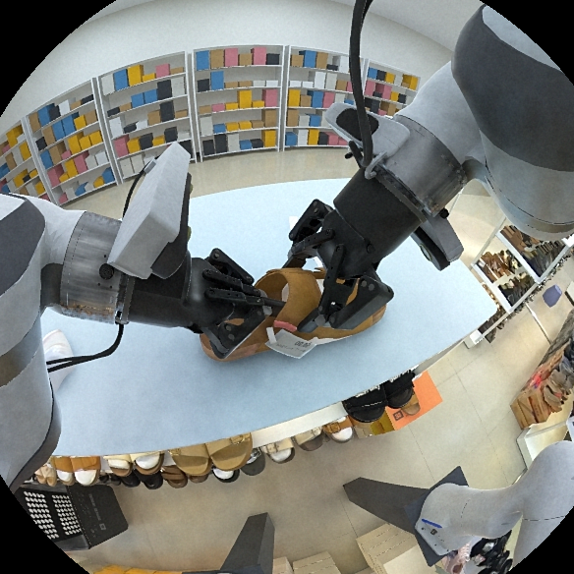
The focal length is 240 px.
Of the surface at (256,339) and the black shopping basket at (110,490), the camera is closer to the surface at (256,339).
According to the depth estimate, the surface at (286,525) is 838 mm from the camera.
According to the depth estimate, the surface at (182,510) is 840 mm from the camera.
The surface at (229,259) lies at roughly 262 mm from the camera.
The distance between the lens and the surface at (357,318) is 202 mm.
